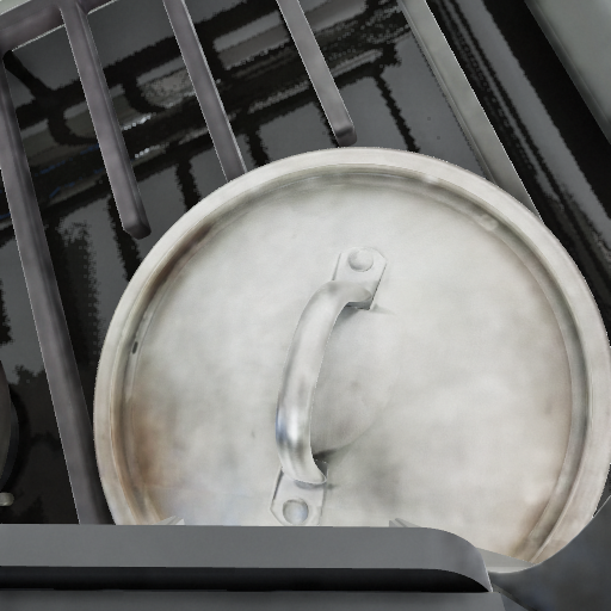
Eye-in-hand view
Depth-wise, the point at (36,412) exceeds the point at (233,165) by 6.0 cm.
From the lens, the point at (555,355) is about 24.4 cm away.
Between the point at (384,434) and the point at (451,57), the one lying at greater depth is the point at (451,57).
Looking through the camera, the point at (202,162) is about 38.1 cm away.
